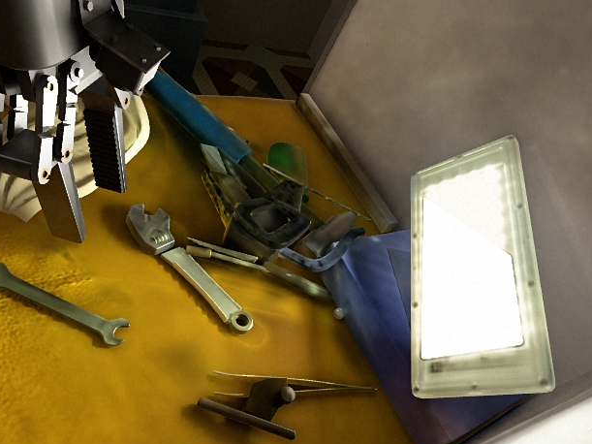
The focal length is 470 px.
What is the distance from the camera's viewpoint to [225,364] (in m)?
0.386

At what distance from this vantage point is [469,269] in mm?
401

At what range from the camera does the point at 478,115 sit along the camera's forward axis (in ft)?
1.596

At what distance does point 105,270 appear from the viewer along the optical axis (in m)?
0.397

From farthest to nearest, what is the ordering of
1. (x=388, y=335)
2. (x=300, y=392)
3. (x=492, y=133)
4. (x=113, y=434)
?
(x=492, y=133), (x=388, y=335), (x=300, y=392), (x=113, y=434)

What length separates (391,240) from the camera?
1.678 ft

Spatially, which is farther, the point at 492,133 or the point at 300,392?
the point at 492,133

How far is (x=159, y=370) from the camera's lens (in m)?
0.361

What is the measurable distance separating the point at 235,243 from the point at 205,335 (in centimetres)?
9.4

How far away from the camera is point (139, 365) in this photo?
35.7 centimetres

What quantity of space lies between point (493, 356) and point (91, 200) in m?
0.368

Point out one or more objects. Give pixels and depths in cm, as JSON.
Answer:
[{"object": "small open end wrench", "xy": [29, 294], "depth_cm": 35.5}, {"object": "silver adjustable wrench", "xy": [218, 301], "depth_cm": 41.6}, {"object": "led floodlight", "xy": [496, 332], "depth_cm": 36.1}]

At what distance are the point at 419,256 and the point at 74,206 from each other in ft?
0.975

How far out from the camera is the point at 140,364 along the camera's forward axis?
358 millimetres

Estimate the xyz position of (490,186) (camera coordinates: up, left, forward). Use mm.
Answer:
(32, -174, 423)

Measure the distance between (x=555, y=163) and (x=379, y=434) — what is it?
0.947 feet

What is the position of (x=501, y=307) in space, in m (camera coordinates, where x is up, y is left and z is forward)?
(-0.067, -0.161, 0.367)

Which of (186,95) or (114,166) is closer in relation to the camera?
(114,166)
